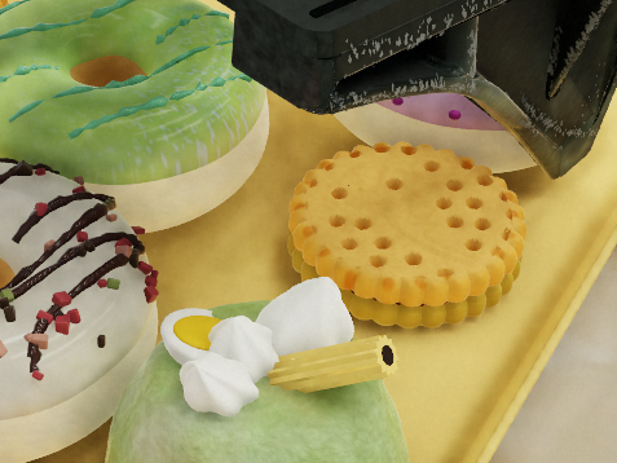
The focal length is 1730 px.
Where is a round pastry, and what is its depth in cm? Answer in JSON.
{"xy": [462, 241], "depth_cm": 34.5}
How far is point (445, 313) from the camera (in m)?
0.340
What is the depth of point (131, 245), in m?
0.319
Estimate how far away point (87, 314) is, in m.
0.305
